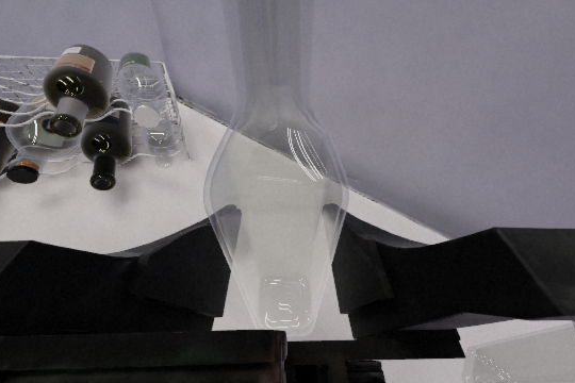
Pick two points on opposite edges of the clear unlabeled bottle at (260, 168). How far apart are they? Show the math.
Physical size ≈ 4.9 cm
Edge pixels: (208, 168), (343, 168)
Size in the image = 343 − 208 = 135 px
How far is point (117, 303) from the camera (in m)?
0.046
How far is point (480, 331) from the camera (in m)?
0.297
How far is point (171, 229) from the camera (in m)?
0.341
